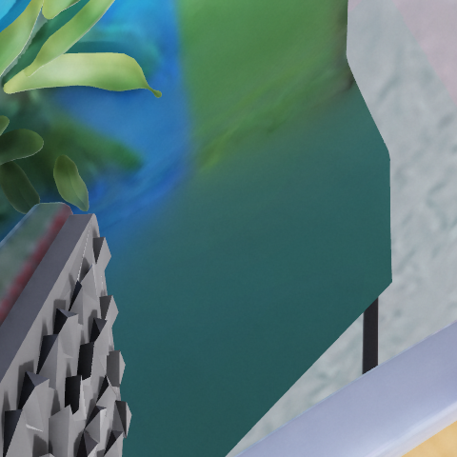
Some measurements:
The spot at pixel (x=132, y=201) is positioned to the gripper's left.
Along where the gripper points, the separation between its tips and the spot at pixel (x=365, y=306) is 26.7 centimeters.
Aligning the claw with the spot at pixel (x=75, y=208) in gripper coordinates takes 6.5 centimeters to the left and 5.7 centimeters down.
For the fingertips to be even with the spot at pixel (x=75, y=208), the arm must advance 17.7 centimeters.
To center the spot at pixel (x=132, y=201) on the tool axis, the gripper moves 4.8 centimeters to the left and 5.8 centimeters down.
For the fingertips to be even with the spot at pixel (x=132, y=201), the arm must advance 18.6 centimeters.
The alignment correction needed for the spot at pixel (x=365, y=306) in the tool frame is 4.1 centimeters to the right and 13.9 centimeters down.
